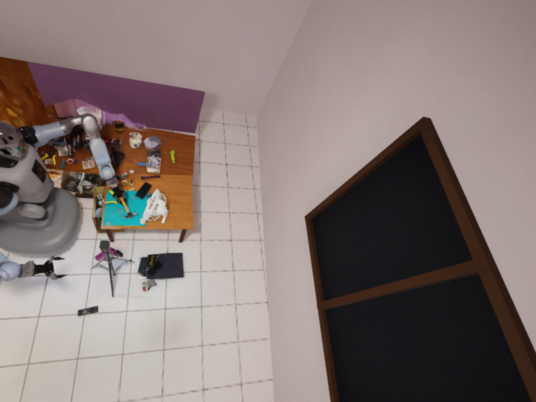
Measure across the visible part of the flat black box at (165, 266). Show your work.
True size ≈ 22.5 cm
Edge pixels: (165, 253), (165, 279)
Apparent size = 279 - 253 = 26 px
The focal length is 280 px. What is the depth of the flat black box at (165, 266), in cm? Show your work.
Depth = focal length × true size / apparent size = 280 × 22.5 / 26 = 242.3 cm
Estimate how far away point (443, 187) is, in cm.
106.3
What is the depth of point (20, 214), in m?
1.919
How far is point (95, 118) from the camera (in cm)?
178.8
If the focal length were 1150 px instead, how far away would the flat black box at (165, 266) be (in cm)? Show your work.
Depth = focal length × true size / apparent size = 1150 × 22.5 / 26 = 995.2 cm
